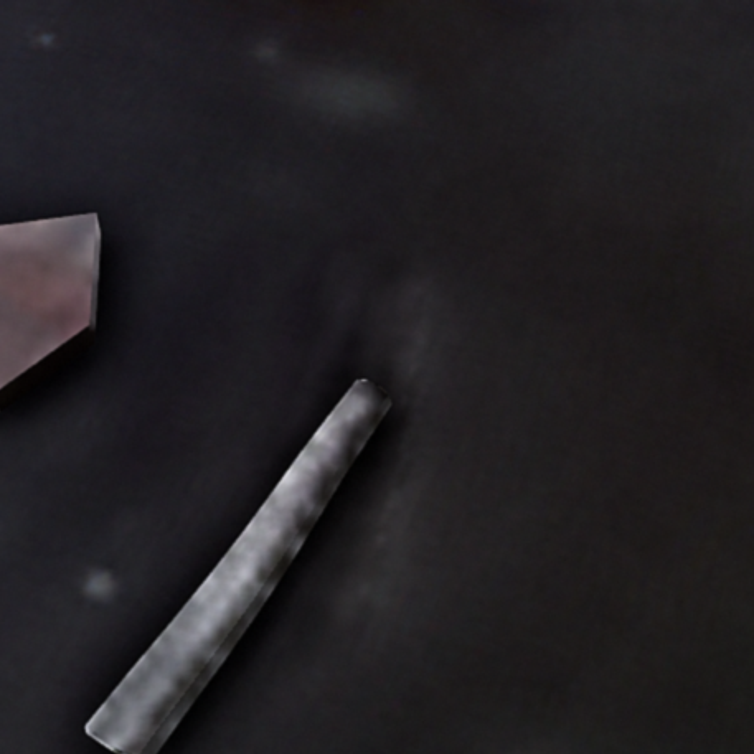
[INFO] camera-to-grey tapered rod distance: 6.0 in.
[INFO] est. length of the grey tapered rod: 2.9 in.
